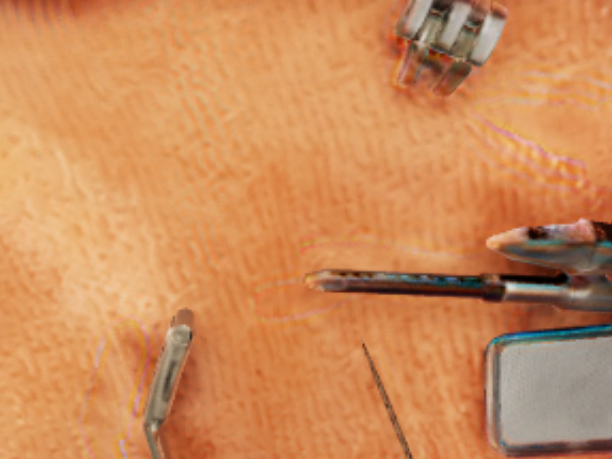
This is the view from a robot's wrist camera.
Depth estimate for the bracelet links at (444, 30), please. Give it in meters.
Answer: Around 0.078m
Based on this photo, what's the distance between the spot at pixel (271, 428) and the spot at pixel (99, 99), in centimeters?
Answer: Around 5.4cm
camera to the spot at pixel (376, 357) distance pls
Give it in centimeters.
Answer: Around 8.9cm
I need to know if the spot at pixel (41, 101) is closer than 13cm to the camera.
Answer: Yes
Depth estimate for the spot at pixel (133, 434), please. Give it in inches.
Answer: Around 3.3in
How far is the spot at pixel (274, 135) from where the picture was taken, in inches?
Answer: Around 3.2in
